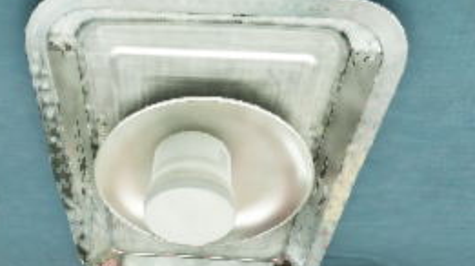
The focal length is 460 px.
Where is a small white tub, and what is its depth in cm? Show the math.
Location: (195, 148)
Opposite edges: (154, 160), (230, 164)
Size in pixels = √((230 − 154)² + (164 − 160)²) = 76 px
Real size ≈ 4.5 cm
Distance = focal length × real size ÷ size in pixels = 460 × 4.5 ÷ 76 = 27.2 cm
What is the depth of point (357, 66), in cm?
23.9
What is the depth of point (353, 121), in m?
0.26
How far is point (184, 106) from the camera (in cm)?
26.4
